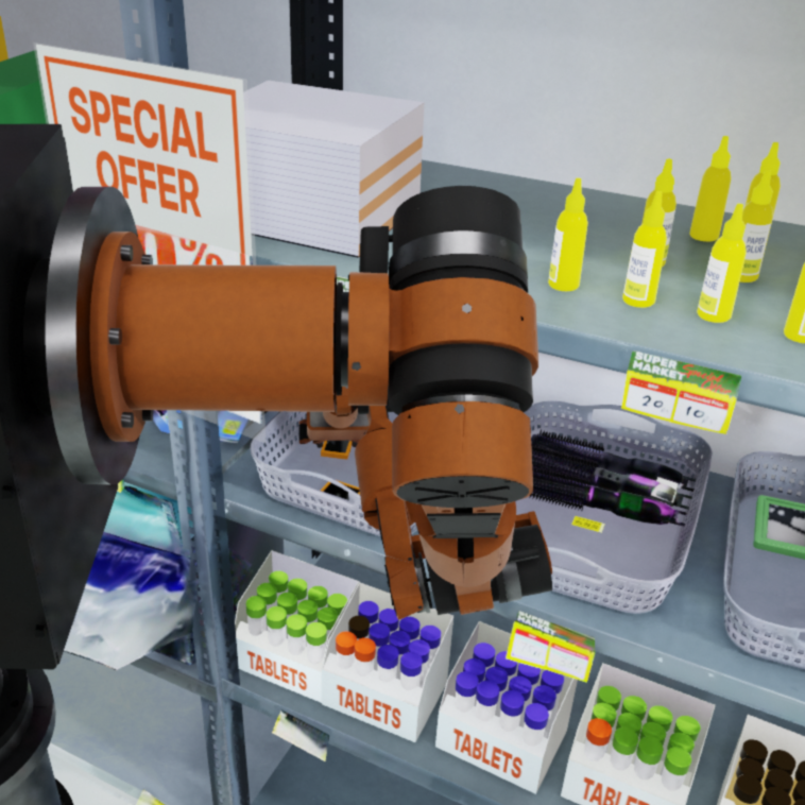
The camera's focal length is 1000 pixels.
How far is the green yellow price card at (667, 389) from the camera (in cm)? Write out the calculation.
Actual span ≈ 10.3 cm
Opposite edges: (625, 380), (734, 405)
Span in the image = √((734 - 625)² + (405 - 380)²) = 112 px
Depth = focal length × actual span / span in the image = 1000 × 10.3 / 112 = 92.0 cm
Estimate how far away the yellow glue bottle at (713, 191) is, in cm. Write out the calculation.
Actual span ≈ 12.0 cm
Opposite edges: (702, 240), (726, 136)
Span in the image = √((726 - 702)² + (240 - 136)²) = 107 px
Depth = focal length × actual span / span in the image = 1000 × 12.0 / 107 = 112.1 cm
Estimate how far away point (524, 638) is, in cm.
123.3
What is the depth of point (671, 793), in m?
1.337
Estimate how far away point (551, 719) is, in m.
1.470
